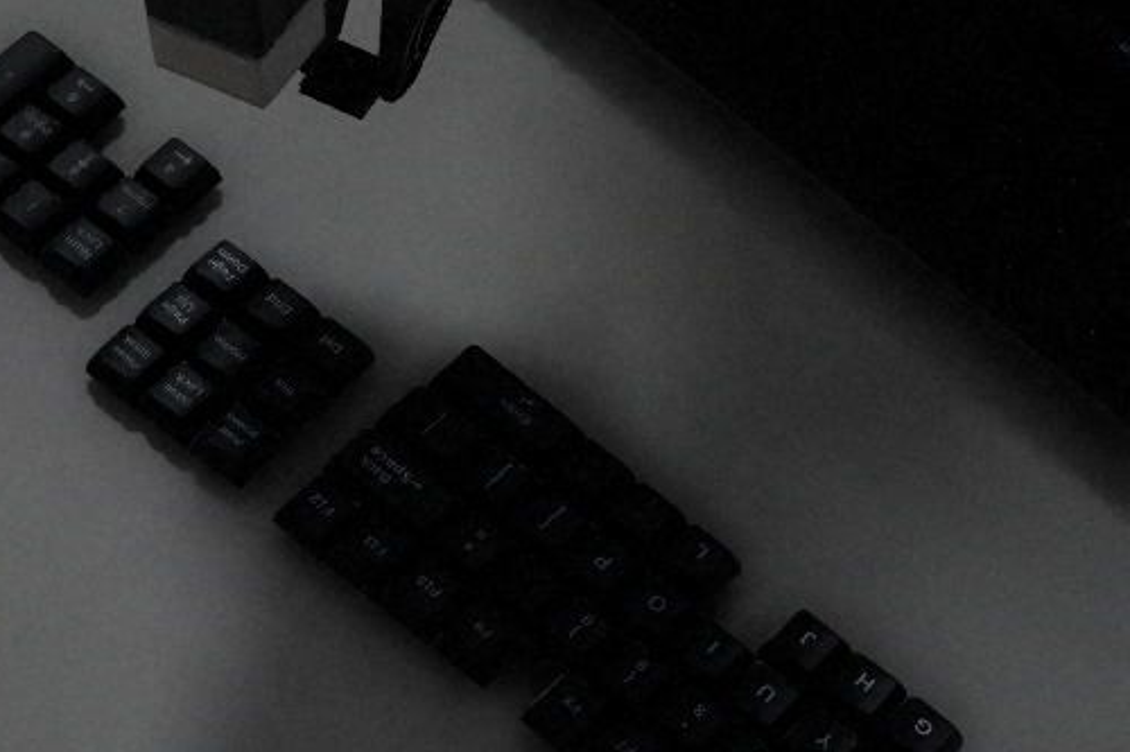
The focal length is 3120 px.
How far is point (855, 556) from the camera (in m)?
0.809
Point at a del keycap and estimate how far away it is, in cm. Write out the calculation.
Position in the image: (337, 360)
Opposite edges: (307, 334), (354, 381)
Size in pixels = sqrt((354 - 307)**2 + (381 - 334)**2) = 66 px
Physical size ~ 1.8 cm
Distance from the camera = focal length * physical size / size in pixels = 3120 * 1.8 / 66 = 85.1 cm
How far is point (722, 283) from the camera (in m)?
0.850
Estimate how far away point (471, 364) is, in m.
0.819
